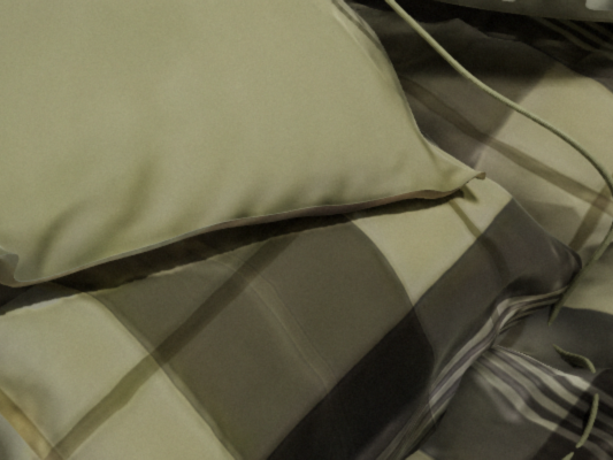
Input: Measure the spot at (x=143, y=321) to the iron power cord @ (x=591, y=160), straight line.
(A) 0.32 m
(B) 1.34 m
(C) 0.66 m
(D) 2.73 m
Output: (A) 0.32 m
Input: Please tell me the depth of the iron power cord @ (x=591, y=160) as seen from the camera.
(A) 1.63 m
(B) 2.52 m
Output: (A) 1.63 m
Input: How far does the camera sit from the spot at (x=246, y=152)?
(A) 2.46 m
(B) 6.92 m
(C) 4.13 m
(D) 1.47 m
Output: (D) 1.47 m
